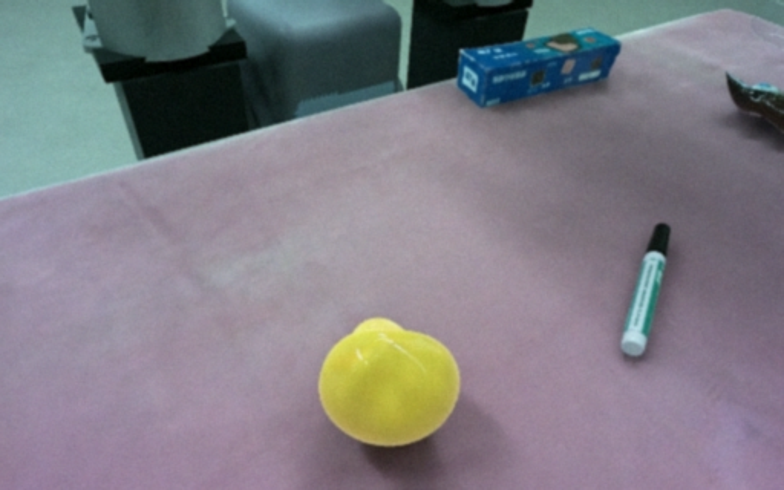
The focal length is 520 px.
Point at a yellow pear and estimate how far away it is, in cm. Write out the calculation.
Location: (382, 385)
Edge pixels: (324, 360), (451, 411)
Apparent span = √((451 - 324)² + (411 - 360)²) = 137 px
True span ≈ 7.1 cm
Depth = focal length · true span / apparent span = 520 · 7.1 / 137 = 26.9 cm
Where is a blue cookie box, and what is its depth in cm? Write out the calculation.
Location: (521, 65)
Edge pixels: (534, 38), (543, 93)
Apparent span = √((543 - 534)² + (93 - 38)²) = 56 px
True span ≈ 7.0 cm
Depth = focal length · true span / apparent span = 520 · 7.0 / 56 = 65.0 cm
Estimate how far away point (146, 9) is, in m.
0.584
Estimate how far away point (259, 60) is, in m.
0.753
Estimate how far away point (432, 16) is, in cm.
87.3
